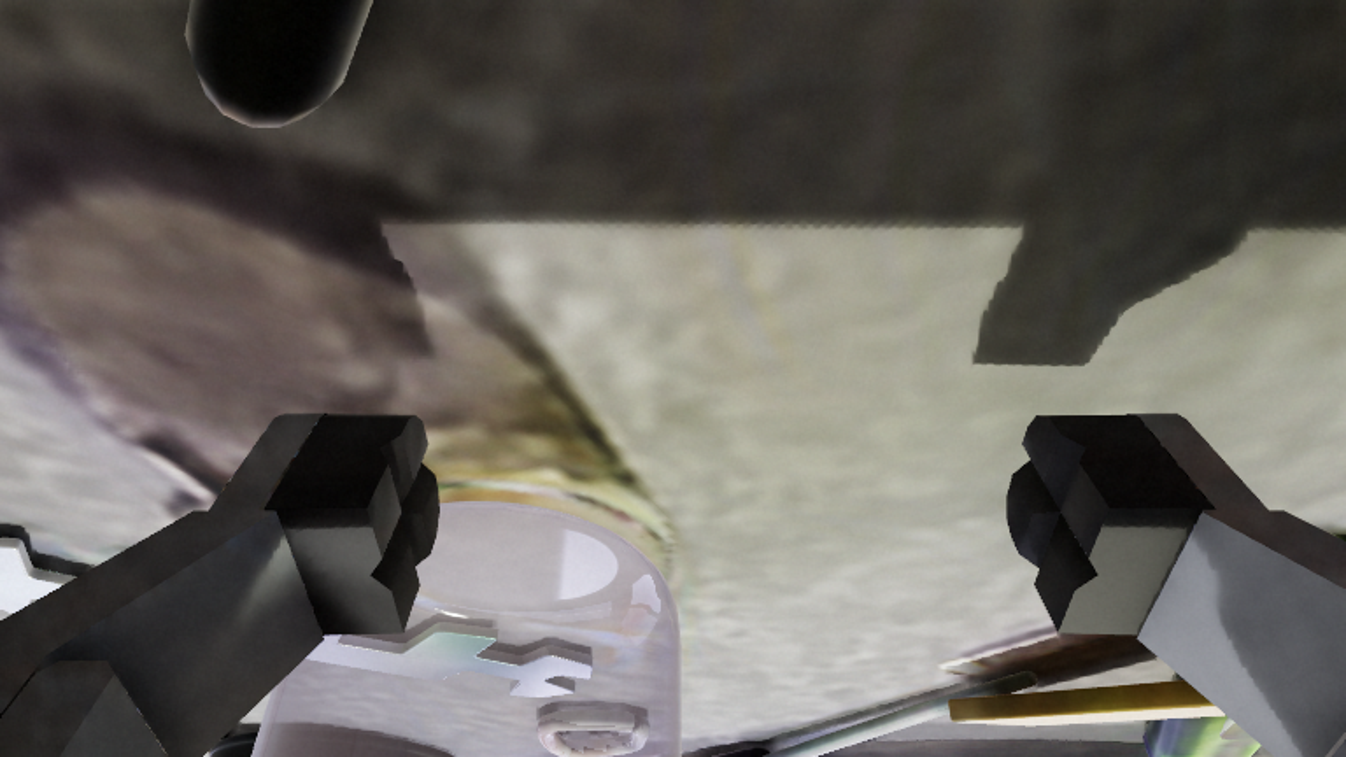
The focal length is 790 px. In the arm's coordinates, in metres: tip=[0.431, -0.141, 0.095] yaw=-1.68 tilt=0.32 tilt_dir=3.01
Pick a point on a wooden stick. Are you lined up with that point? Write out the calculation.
Wooden stick: pixel (964, 712)
Spot straight below the gripper: (720, 361)
Offset right in the picture: about 0.062 m
Offset up in the picture: about -0.117 m
Picture right, in the arm's axes = (cos(yaw), sin(yaw)) = (cos(-1.68), sin(-1.68)) = (-0.109, -0.994)
Picture up, in the arm's axes = (-sin(yaw), cos(yaw)) = (0.994, -0.109)
Move = offset right * picture right + offset up * picture up = 0.062 * (-0.109, -0.994) + (-0.117) * (0.994, -0.109) = (-0.123, -0.049) m
New position = tip + move = (0.431, -0.141) + (-0.123, -0.049) = (0.308, -0.190) m
Distance to move = sqrt((-0.123)^2 + (-0.049)^2) = 0.132 m
Lined up (within 0.02 m)? 0.132 >= 0.02, so no
